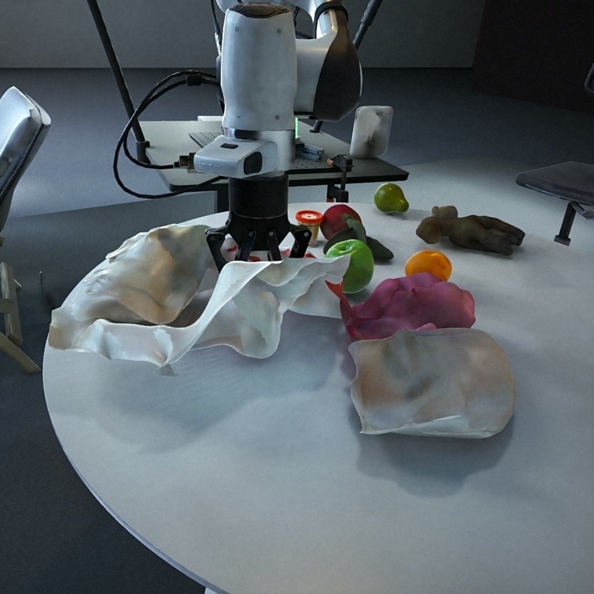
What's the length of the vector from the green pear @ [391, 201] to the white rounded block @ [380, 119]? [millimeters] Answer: 363 mm
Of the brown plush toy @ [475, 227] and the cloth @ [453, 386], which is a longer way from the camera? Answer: The brown plush toy
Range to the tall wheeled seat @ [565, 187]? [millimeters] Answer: 1816 mm
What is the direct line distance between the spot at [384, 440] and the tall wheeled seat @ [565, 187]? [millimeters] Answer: 1573 mm
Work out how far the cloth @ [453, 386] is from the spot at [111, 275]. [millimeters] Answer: 435 mm
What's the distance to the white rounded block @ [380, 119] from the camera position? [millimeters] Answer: 1426 mm
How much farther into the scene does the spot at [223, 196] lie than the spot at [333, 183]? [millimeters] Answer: 681 mm
